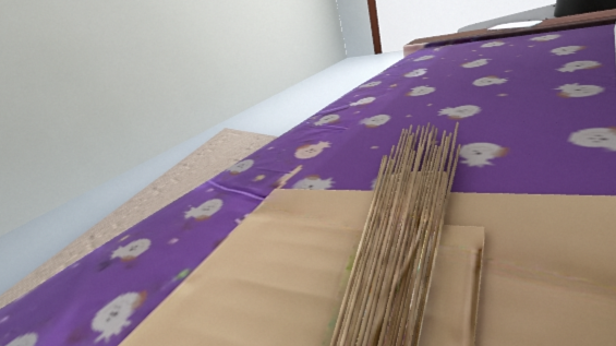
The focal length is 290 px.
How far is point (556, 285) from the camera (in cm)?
15.5
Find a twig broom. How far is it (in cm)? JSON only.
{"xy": [386, 287], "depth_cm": 16.1}
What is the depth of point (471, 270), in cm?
17.1
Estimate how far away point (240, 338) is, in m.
0.175
